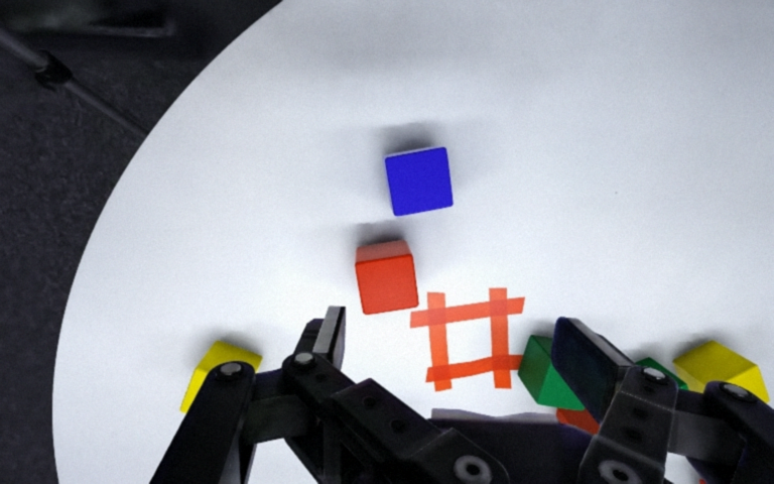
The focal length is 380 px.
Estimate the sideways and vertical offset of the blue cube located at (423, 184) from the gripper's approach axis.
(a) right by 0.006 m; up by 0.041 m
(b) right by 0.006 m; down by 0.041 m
(a) right by 0.006 m; up by 0.041 m
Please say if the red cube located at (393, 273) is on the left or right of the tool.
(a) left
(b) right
(a) left
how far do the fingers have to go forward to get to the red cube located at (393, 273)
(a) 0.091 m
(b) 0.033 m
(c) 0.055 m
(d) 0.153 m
(d) 0.153 m
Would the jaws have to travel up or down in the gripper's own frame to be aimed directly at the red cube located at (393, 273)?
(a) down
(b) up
(a) down
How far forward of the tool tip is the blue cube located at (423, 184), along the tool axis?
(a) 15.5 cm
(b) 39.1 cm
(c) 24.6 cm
(a) 15.5 cm
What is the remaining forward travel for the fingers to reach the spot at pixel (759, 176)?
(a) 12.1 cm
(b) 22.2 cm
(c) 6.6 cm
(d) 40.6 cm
(b) 22.2 cm
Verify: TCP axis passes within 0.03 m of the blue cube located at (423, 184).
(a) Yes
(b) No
(b) No
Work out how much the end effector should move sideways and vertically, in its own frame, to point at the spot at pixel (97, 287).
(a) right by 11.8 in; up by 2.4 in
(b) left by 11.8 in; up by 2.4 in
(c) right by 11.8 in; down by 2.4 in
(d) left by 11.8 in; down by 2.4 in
(d) left by 11.8 in; down by 2.4 in
